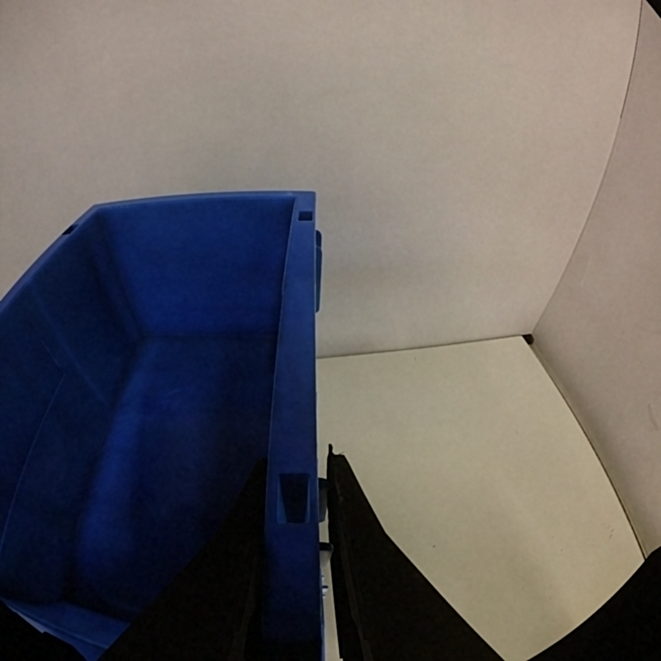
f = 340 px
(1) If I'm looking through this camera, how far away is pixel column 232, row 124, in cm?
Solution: around 28.9 centimeters
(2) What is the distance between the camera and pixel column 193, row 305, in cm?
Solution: around 23.1 centimeters
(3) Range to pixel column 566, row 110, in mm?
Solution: around 312 millimeters
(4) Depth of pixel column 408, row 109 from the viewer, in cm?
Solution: around 30.7 centimeters
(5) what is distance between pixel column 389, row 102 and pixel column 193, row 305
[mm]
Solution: around 281 millimeters
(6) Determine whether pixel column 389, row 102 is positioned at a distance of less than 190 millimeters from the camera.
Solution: no
